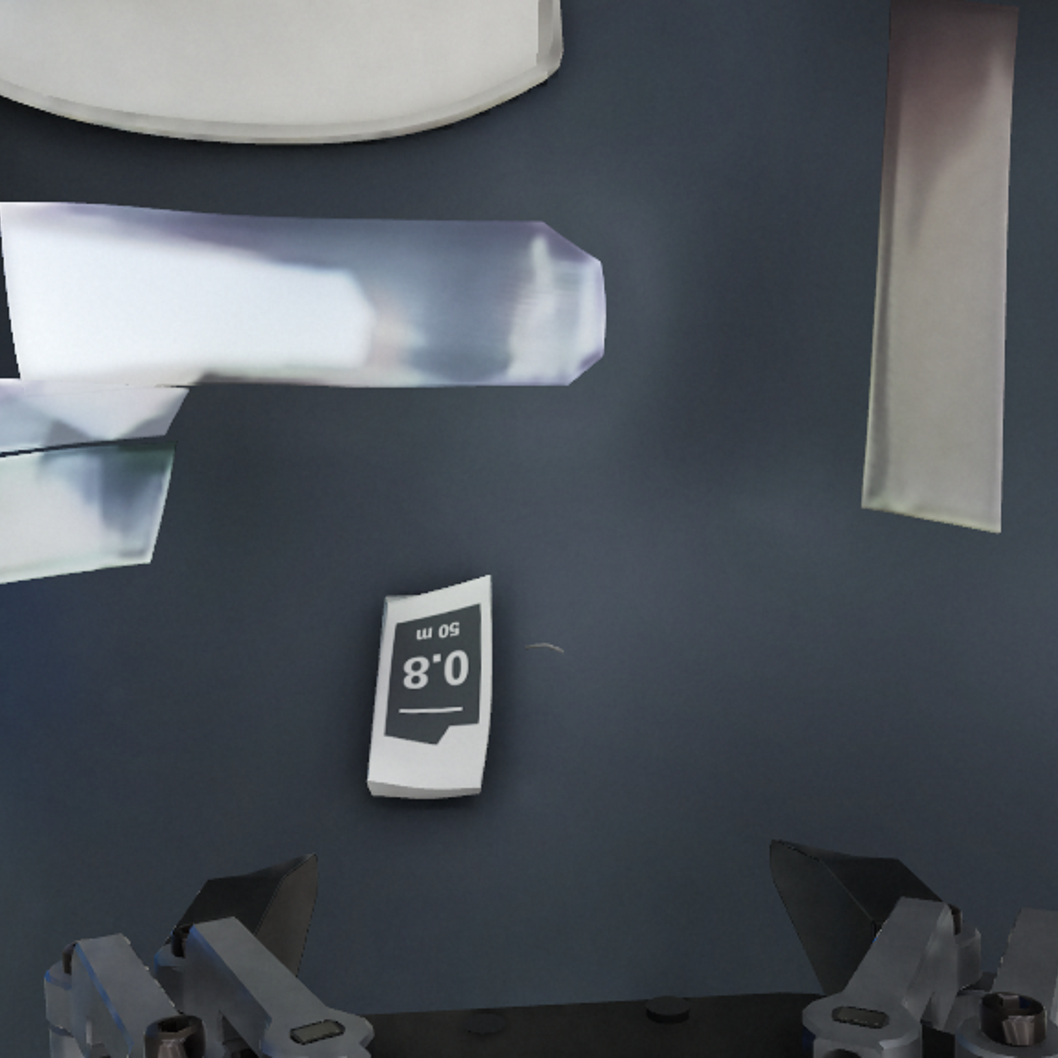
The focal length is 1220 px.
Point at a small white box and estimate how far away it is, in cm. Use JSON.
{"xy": [428, 676], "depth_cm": 31.6}
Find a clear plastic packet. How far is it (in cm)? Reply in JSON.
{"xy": [316, 303], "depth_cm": 38.2}
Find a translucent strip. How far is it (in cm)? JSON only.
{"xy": [939, 190], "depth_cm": 39.3}
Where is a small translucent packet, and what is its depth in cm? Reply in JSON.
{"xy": [52, 517], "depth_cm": 35.3}
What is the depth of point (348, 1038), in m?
0.12
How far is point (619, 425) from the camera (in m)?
0.36
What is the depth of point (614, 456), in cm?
35.8
